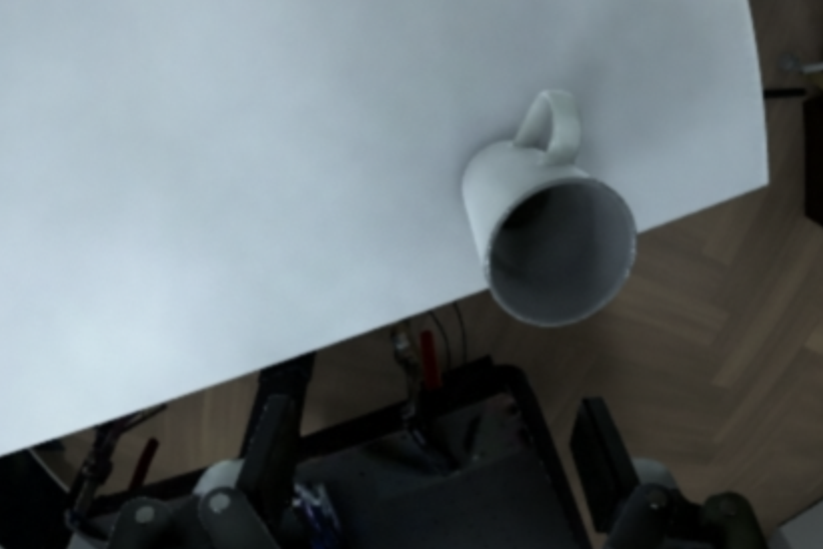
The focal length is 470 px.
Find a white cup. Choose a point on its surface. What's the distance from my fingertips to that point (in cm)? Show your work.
Where the fingertips would meet: pixel (435, 394), depth ~ 15.0 cm
White cup: pixel (583, 255), depth ~ 28.0 cm
Ahead = object depth - fingertip depth = 28.0 - 15.0 = 13.0 cm
Right of the fingertips ~ 9.6 cm
Down from the fingertips ~ -5.6 cm
Straight-line distance = sqrt(ahead**2 + right**2 + down**2) = sqrt(13.0**2 + 9.6**2 + (-5.6)**2) = 17.1 cm
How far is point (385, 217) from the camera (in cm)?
35.0
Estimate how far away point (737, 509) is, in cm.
8.6
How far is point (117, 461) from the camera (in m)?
1.51
